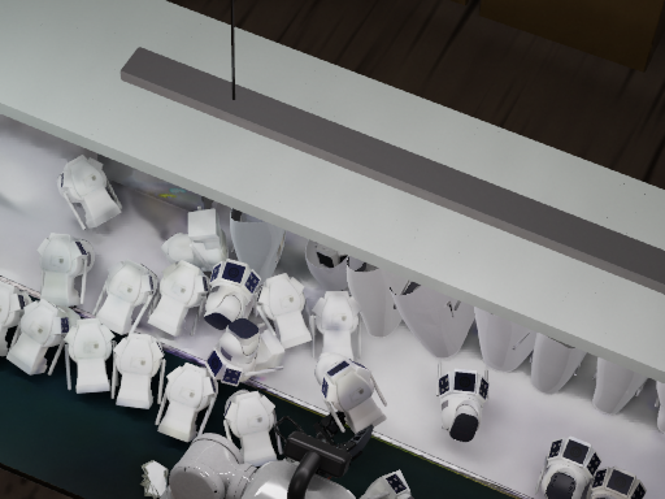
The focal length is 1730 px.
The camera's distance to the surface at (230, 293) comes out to 4.06 m.
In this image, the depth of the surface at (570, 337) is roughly 3.57 m.
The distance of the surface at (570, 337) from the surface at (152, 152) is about 1.00 m.
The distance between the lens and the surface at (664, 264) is 2.80 m.
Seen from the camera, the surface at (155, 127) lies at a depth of 3.85 m.
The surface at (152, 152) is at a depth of 3.81 m.
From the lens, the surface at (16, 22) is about 4.02 m away.
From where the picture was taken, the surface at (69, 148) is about 4.50 m away.
